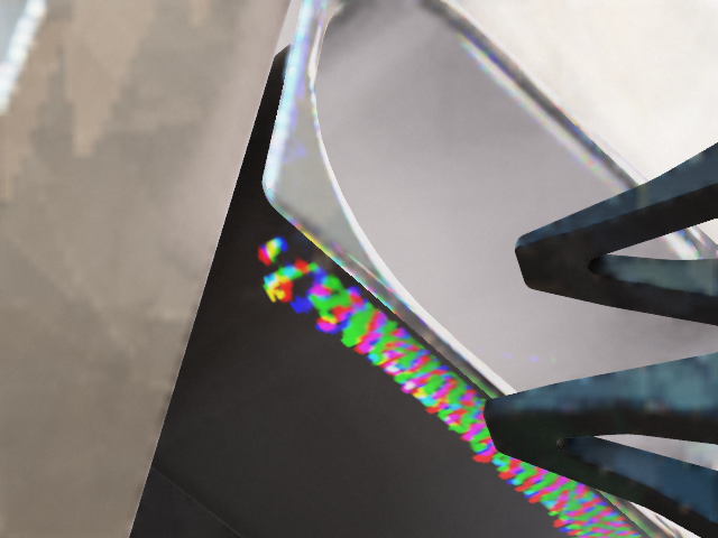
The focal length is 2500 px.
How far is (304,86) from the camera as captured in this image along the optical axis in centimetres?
50.8

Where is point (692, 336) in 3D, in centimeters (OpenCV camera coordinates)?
(8.1, 1.6, 60.6)

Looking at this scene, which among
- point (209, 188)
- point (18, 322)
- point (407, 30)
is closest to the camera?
point (18, 322)

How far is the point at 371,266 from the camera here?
499mm

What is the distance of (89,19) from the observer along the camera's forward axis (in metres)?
0.484

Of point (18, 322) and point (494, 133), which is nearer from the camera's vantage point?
point (18, 322)

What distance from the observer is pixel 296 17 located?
0.574m

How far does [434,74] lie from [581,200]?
5.1 centimetres

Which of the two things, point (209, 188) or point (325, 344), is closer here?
point (209, 188)

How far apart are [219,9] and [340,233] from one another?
0.184 feet

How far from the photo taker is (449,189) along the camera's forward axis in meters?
0.599

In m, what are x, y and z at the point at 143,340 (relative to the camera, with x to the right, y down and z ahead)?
(-0.040, 0.013, 0.462)

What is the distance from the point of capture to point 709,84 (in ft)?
2.136

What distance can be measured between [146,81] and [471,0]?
11.8 cm

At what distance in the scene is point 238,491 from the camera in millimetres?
568

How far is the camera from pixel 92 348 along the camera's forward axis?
0.452m

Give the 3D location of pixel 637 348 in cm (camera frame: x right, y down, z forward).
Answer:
(6.9, 1.9, 61.4)

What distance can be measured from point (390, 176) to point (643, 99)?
0.071 metres

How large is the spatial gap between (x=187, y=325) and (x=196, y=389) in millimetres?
75

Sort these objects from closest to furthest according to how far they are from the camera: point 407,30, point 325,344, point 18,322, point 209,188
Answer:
point 18,322, point 209,188, point 325,344, point 407,30

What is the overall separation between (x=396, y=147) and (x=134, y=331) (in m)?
0.145

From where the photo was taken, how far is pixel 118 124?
479 mm

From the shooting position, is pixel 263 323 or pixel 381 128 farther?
pixel 381 128
